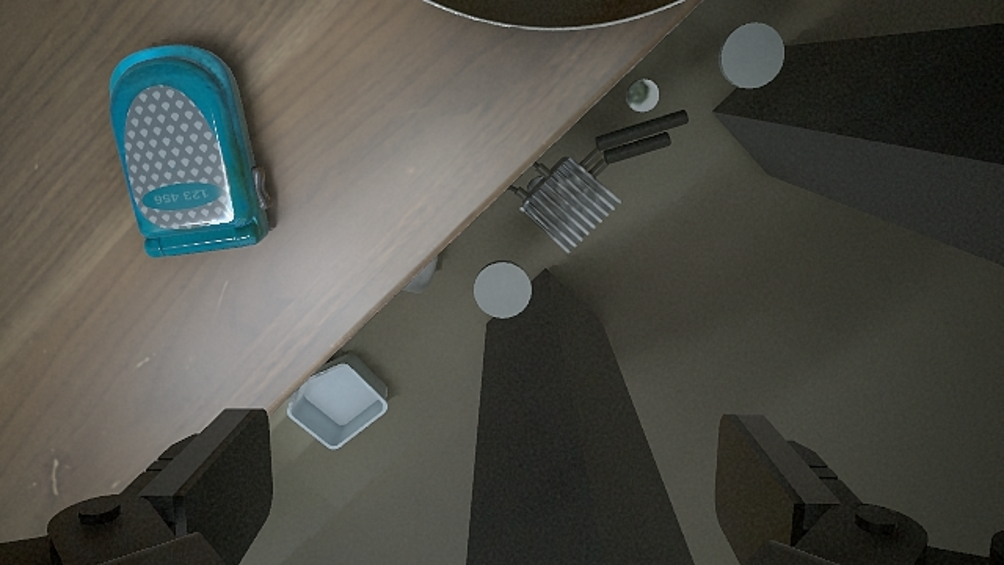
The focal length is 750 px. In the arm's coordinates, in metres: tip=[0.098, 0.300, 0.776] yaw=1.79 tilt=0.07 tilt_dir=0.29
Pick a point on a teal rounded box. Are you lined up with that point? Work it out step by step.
Teal rounded box: at (178, 113)
Where the gripper would land: (504, 139)
Offset right in the image ≈ -0.133 m
Offset up in the image ≈ 0.055 m
Image right, in the arm's axes = (cos(yaw), sin(yaw)) = (cos(1.79), sin(1.79)) = (-0.217, 0.976)
Image up, in the arm's axes = (-sin(yaw), cos(yaw)) = (-0.976, -0.217)
Move = offset right · image right + offset up · image up = -0.133 · (-0.217, 0.976) + 0.055 · (-0.976, -0.217) = (-0.025, -0.142) m
Target = tip + move = (0.098, 0.300) + (-0.025, -0.142) = (0.073, 0.158) m
Distance to move = √((-0.025)² + (-0.142)²) = 0.144 m
Lined up (within 0.02 m)? 0.144 ≥ 0.02, so no
